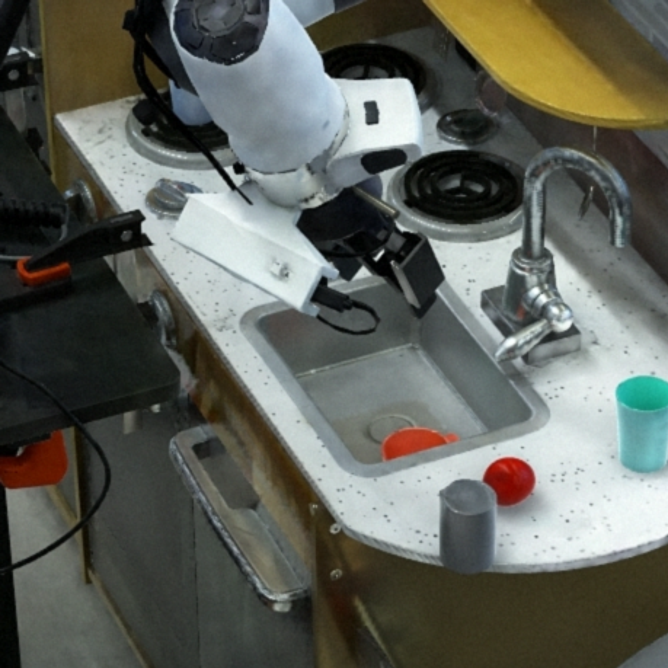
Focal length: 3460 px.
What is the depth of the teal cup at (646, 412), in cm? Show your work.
Actual size ~ 7.8 cm
Edge pixels: (646, 375), (646, 472)
Size in the image = 472 - 375 = 97 px
Distance from the camera = focal length * actual size / size in the image = 3460 * 7.8 / 97 = 278.2 cm
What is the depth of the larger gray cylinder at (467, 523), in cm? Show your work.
Actual size ~ 7.4 cm
Edge pixels: (467, 479), (467, 574)
Size in the image = 574 - 479 = 95 px
Distance from the camera = focal length * actual size / size in the image = 3460 * 7.4 / 95 = 269.5 cm
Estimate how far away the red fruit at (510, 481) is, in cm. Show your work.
Actual size ~ 3.7 cm
Edge pixels: (498, 459), (522, 500)
Size in the image = sqrt((522 - 498)**2 + (500 - 459)**2) = 48 px
Distance from the camera = focal length * actual size / size in the image = 3460 * 3.7 / 48 = 266.7 cm
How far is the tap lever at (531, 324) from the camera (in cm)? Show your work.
Actual size ~ 6.5 cm
Edge pixels: (499, 344), (566, 304)
Size in the image = sqrt((566 - 499)**2 + (344 - 304)**2) = 78 px
Distance from the camera = focal length * actual size / size in the image = 3460 * 6.5 / 78 = 288.3 cm
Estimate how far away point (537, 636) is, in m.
2.919
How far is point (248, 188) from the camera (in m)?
2.459
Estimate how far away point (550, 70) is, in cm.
277.6
